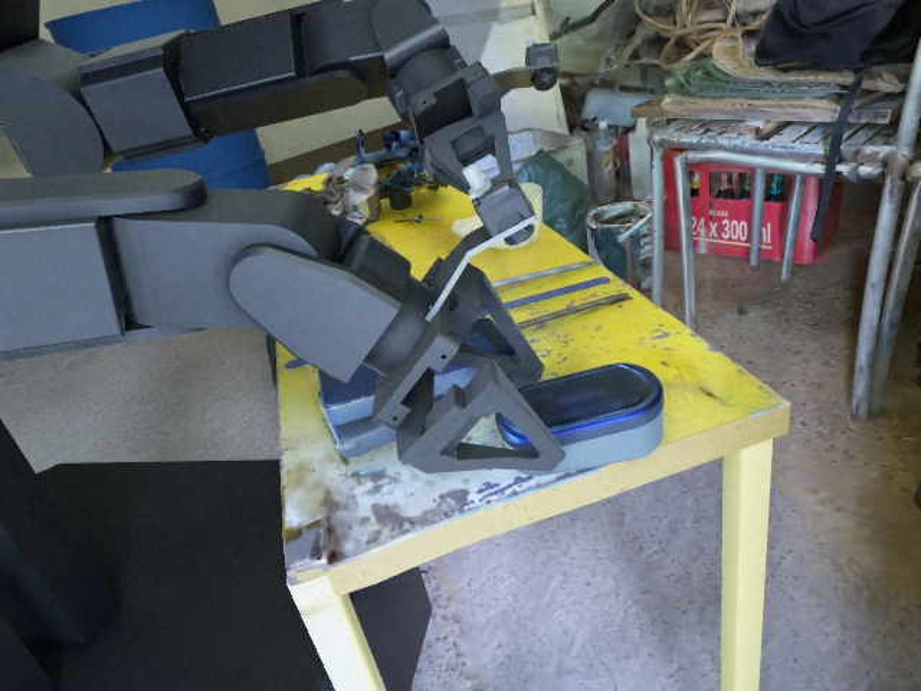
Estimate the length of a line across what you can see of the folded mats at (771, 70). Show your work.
Physical size ≈ 29.6 cm
Opposite edges: (679, 69), (861, 71)
Size in pixels = √((861 - 679)² + (71 - 69)²) = 182 px
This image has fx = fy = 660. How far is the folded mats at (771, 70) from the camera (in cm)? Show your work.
Distance from the camera = focal length × physical size / size in pixels = 660 × 29.6 / 182 = 107.3 cm
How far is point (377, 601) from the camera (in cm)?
69.9
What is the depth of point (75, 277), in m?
0.308
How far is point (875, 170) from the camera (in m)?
0.930
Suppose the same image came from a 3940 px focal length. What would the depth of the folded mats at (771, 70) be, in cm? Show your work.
Distance from the camera = focal length × physical size / size in pixels = 3940 × 29.6 / 182 = 640.8 cm
